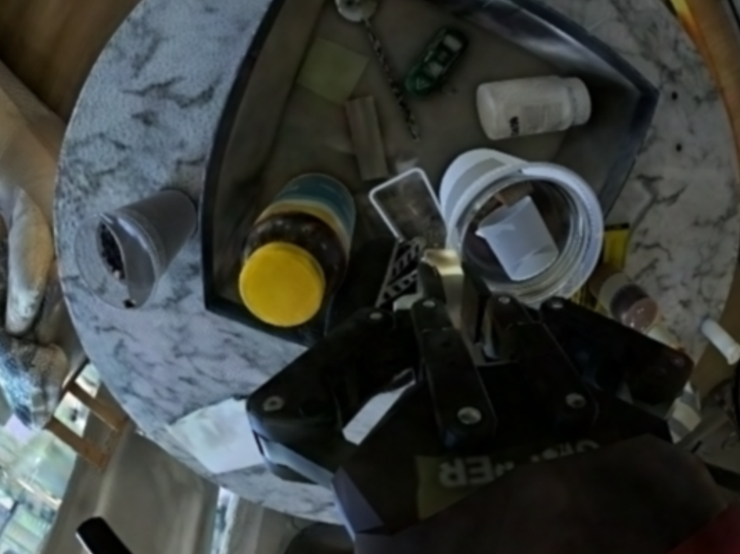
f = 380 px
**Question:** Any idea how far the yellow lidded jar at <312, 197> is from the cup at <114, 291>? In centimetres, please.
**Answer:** 21.2 cm.

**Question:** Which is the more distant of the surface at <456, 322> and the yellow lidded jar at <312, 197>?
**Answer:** The yellow lidded jar at <312, 197>.

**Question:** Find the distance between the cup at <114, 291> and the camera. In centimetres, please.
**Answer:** 30.4 cm.

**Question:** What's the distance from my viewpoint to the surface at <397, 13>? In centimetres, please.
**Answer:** 28.1 cm.

